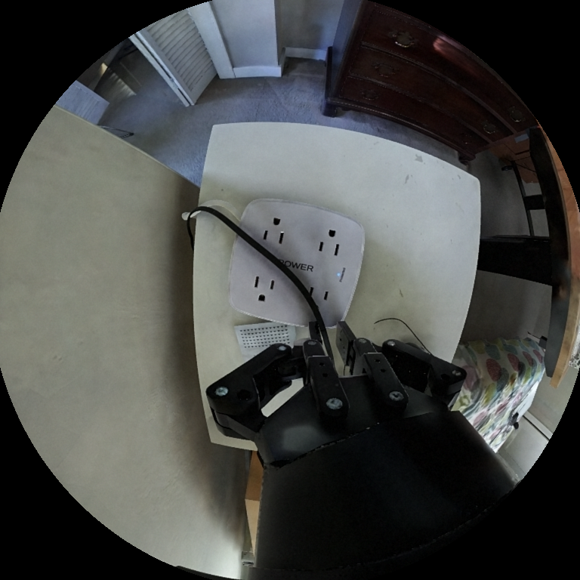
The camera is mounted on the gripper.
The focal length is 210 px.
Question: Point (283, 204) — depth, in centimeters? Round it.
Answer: approx. 15 centimeters

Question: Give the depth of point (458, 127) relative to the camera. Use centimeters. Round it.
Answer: approx. 50 centimeters

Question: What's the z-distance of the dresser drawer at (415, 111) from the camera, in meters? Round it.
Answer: approx. 0.53 meters

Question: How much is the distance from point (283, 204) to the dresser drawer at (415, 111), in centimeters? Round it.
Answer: approx. 96 centimeters

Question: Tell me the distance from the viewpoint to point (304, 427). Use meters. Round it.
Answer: approx. 0.06 meters

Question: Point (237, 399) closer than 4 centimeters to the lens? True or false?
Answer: false

